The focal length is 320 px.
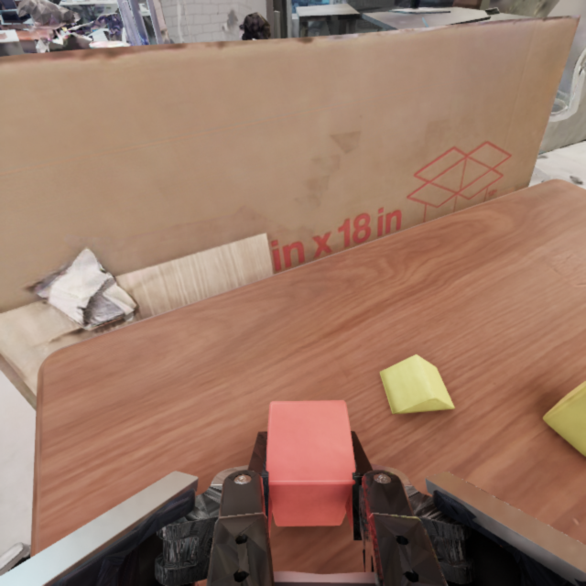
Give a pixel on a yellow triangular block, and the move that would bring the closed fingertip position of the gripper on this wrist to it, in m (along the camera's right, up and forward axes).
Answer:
[417, 395], offset (0.069, 0.009, 0.052)

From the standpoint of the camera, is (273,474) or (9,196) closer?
(273,474)

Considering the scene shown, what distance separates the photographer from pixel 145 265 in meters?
0.254

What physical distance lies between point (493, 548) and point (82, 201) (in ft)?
0.882

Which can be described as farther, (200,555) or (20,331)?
(20,331)

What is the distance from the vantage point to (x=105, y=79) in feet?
0.636

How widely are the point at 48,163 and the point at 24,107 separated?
0.030 metres

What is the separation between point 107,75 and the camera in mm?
193

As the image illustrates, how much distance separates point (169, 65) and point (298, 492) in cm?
24.7

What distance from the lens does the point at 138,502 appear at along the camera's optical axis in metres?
0.082

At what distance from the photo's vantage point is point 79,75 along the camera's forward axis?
0.188m

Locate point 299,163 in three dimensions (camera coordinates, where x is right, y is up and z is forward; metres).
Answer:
(0.006, 0.111, 0.272)

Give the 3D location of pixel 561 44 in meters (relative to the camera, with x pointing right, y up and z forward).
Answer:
(0.284, 0.263, 0.337)

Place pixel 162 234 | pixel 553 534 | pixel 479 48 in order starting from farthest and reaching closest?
pixel 479 48 → pixel 162 234 → pixel 553 534

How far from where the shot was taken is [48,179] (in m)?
0.204

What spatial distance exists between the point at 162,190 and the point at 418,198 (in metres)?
0.264

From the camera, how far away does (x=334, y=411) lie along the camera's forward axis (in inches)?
4.64

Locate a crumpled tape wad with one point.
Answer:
(92,294)

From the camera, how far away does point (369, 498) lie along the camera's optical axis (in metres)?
0.085
